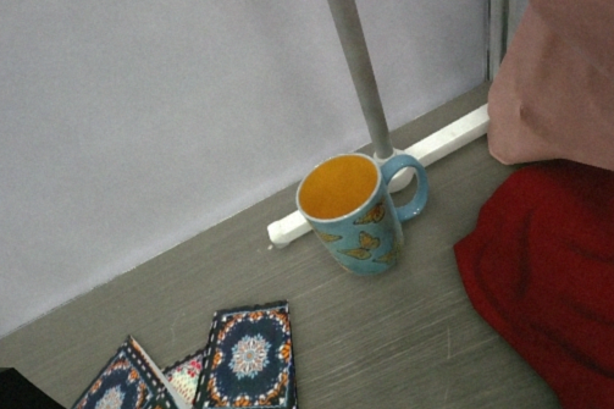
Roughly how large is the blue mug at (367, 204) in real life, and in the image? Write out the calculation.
Real size ~ 12.2 cm
Endpoints: (321, 240), (421, 163)
Apparent size = sqrt((421 - 321)**2 + (240 - 163)**2) = 126 px
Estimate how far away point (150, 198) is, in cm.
50.0
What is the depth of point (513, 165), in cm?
35.9
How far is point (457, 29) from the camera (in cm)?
43.4
